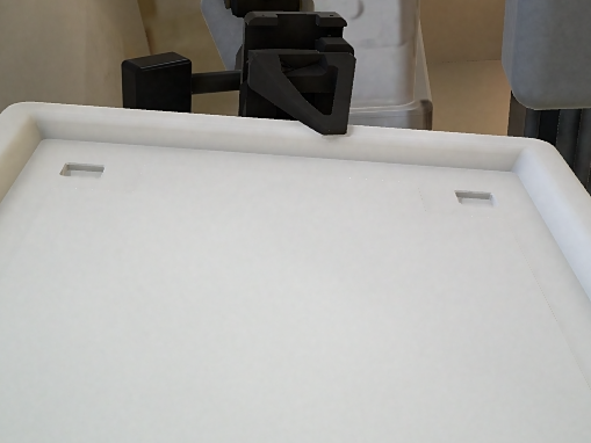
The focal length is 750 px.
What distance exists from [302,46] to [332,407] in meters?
0.300

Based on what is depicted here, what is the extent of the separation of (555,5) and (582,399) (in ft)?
1.051

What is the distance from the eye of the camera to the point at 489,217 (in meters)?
0.383

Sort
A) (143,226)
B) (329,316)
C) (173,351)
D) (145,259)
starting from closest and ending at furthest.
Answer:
(173,351) < (329,316) < (145,259) < (143,226)

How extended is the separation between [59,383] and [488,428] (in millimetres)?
145

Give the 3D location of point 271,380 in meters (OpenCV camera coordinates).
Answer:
(-0.009, 0.056, 0.261)

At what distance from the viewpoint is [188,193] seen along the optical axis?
0.374 meters

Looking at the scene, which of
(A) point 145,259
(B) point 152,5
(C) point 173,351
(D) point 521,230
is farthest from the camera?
(B) point 152,5

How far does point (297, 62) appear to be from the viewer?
47.1 centimetres

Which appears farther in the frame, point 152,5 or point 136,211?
point 152,5

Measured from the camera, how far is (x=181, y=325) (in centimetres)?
28.3

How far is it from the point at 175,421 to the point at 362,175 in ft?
0.681

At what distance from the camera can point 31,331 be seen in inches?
10.71

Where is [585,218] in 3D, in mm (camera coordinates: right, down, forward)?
(138, -1, 363)

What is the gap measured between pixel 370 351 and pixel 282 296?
1.81 inches

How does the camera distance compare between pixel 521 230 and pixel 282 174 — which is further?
pixel 282 174

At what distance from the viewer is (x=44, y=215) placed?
1.128 feet

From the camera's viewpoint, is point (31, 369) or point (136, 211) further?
point (136, 211)

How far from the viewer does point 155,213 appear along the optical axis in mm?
354

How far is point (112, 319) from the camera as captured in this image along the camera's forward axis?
0.926 ft

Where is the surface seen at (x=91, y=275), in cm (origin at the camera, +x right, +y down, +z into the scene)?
(-8.4, 2.2, 30.6)

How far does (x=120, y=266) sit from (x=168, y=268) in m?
0.020

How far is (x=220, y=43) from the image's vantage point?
0.549m
